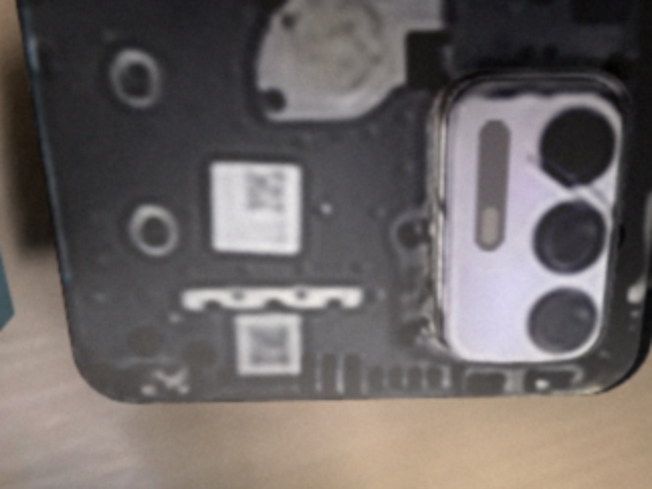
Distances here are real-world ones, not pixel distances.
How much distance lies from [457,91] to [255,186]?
0.080ft

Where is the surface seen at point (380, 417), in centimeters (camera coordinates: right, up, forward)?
(0.8, -2.4, 10.3)

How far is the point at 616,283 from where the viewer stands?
85mm

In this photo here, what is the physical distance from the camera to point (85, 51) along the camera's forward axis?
0.08 m

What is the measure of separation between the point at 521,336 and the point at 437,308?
0.034 ft

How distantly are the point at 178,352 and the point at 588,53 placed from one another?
0.189 ft

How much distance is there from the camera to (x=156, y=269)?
0.284 feet

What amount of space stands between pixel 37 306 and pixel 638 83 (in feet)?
0.26

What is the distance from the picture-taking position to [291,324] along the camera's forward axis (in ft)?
0.29

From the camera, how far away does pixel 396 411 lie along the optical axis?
0.336 feet

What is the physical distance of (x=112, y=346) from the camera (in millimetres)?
90

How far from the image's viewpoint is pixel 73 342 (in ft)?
0.29

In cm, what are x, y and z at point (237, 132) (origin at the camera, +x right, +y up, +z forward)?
(-0.9, 1.2, 8.1)

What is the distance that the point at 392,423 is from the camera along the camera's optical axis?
103 mm

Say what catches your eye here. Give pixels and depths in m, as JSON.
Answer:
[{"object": "black phone component", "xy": [513, 154], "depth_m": 0.077}]
